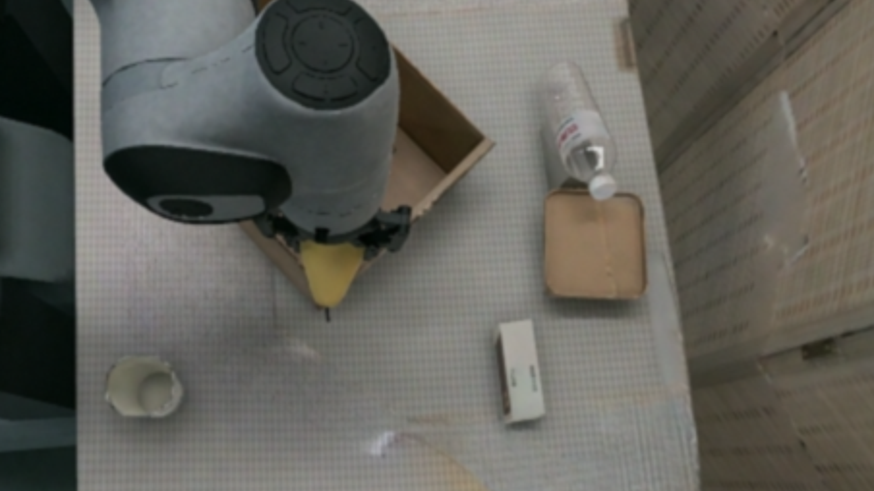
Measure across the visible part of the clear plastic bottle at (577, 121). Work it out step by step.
True size ≈ 5.7 cm
Edge pixels: (553, 132), (600, 112)
Apparent size = sqrt((600 - 553)^2 + (132 - 112)^2) = 51 px
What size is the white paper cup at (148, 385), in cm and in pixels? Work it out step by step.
True size ≈ 7.9 cm
Edge pixels: (104, 385), (181, 385)
Apparent size = 181 - 104 = 77 px
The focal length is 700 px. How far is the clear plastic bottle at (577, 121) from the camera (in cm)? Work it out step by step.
Distance = focal length * true size / apparent size = 700 * 5.7 / 51 = 78.2 cm
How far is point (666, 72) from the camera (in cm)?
136.0
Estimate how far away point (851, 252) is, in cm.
76.1
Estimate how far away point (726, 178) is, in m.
1.152
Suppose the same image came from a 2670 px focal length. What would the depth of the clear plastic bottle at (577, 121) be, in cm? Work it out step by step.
Distance = focal length * true size / apparent size = 2670 * 5.7 / 51 = 298.4 cm
